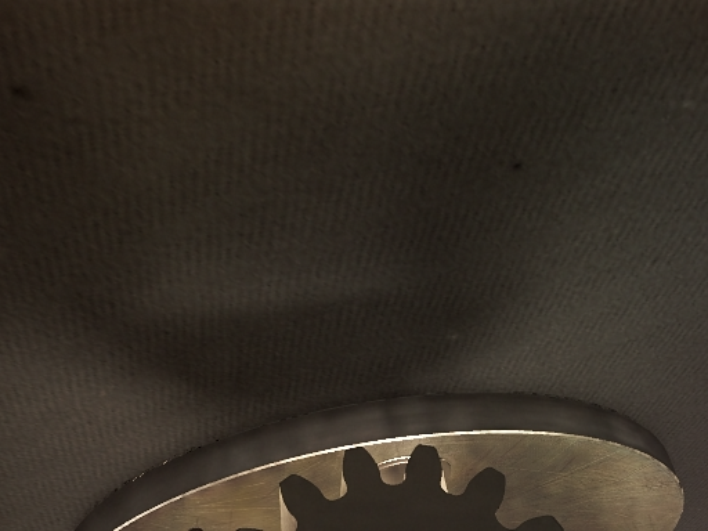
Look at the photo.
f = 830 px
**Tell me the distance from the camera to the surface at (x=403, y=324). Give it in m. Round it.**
0.12

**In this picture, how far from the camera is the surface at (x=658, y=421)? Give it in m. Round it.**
0.16

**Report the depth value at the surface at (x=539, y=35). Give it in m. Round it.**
0.08

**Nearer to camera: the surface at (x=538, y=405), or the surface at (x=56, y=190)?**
surface at (x=56, y=190)

